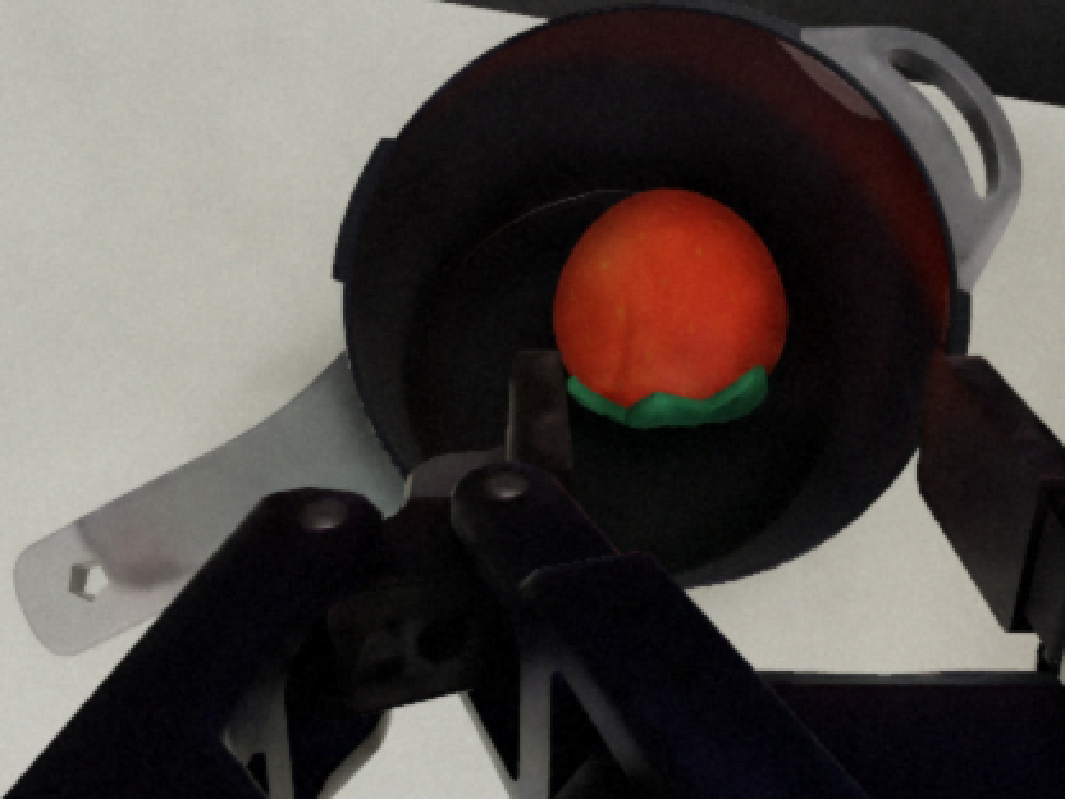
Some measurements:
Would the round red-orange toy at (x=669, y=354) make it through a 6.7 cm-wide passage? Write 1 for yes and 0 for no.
1
